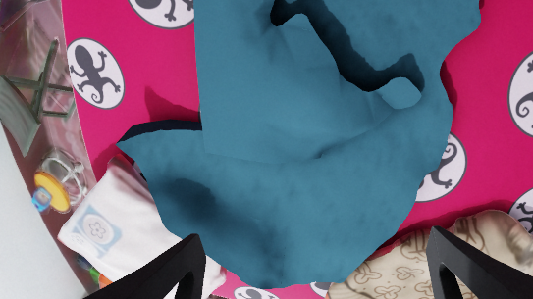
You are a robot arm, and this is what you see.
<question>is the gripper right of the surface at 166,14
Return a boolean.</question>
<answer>true</answer>
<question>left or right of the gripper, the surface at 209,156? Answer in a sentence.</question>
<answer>The side of the gripper that the surface at 209,156 is on is the left.</answer>
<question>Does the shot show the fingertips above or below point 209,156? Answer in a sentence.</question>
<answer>The fingertips appear below point 209,156 in the shot.</answer>
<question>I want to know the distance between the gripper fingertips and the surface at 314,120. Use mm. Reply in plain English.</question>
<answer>Straight-line range from the fingertips to the surface at 314,120: 188 mm.</answer>
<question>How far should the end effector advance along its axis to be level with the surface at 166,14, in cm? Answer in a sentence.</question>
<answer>Moving straight along its axis, the tool tip reaches the level of the surface at 166,14 after 26.7 cm.</answer>
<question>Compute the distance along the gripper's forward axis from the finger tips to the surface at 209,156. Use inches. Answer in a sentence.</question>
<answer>Only counting the approach direction, the surface at 209,156 is forward of the fingertip plane by 10.5 in.</answer>
